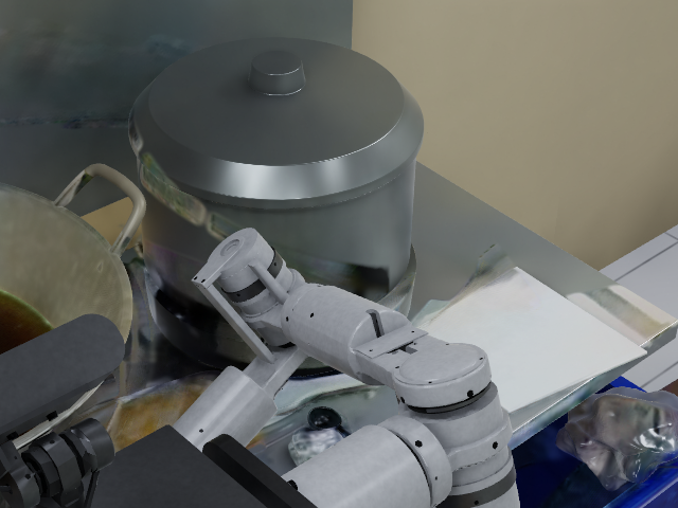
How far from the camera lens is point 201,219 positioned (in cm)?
201.9

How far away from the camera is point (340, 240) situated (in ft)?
6.686

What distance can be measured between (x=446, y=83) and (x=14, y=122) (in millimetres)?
1024

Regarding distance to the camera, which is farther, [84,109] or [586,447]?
[586,447]

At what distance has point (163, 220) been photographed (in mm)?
2076

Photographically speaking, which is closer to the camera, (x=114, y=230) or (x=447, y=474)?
(x=447, y=474)

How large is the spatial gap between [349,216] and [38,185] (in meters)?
0.627

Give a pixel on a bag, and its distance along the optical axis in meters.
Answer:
[624,453], 2.542 meters

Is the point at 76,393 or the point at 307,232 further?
the point at 307,232

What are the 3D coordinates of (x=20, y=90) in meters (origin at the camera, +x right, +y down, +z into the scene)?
(-0.486, -0.250, 2.291)

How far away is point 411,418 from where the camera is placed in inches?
49.73

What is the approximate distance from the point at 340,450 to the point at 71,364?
12.41 inches

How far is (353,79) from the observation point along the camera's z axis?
2.130 m

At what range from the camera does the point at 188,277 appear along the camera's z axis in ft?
6.875

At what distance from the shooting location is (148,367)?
85.03 inches

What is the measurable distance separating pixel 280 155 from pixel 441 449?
31.72 inches

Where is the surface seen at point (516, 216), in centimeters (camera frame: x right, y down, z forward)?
(40.7, -8.6, 343.4)

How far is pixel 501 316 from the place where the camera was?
2.266 m
